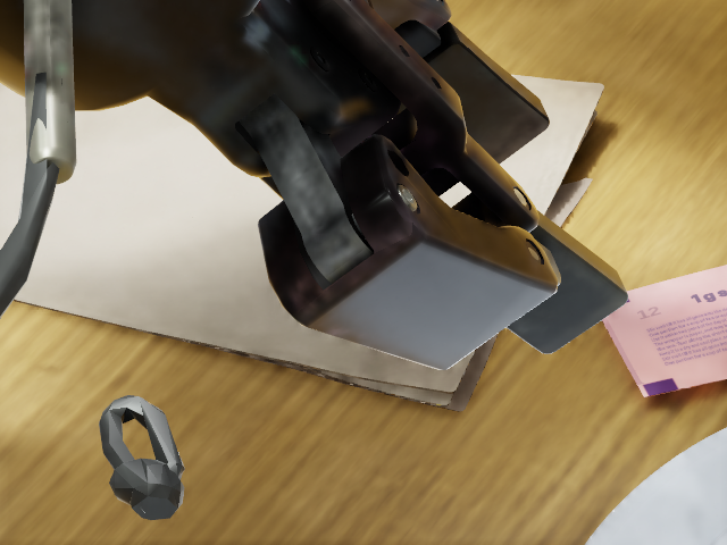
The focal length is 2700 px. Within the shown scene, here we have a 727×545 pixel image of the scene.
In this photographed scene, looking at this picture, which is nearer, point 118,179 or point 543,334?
point 543,334

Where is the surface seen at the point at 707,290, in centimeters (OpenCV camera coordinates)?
(7.8, 0.4, 61.6)

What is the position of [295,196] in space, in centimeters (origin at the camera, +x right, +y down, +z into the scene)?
(-1.1, -1.3, 45.0)

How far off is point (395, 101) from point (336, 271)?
50mm

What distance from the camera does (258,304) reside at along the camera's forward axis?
2.036 feet

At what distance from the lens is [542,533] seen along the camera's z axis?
0.572 metres

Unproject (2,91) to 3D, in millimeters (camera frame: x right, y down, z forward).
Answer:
(-90, -45, 678)

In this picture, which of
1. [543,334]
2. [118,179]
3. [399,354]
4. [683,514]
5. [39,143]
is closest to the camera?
[39,143]

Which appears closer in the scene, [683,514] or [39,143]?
[39,143]

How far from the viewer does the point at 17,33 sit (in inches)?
16.98

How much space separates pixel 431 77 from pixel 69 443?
15.4cm

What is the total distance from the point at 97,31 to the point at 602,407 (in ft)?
0.662

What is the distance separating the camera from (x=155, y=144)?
66.2 cm

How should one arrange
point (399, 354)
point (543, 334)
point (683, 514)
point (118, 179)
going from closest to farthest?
point (399, 354), point (543, 334), point (683, 514), point (118, 179)

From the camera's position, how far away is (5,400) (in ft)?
1.990

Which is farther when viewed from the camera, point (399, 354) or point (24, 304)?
point (24, 304)

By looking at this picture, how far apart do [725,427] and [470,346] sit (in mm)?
121

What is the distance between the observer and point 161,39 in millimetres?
436

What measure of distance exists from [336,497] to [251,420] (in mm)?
30

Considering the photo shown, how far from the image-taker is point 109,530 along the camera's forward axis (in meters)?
0.578

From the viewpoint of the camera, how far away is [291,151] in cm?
45.2

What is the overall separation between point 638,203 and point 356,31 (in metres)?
0.184

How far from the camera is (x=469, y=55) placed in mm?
544
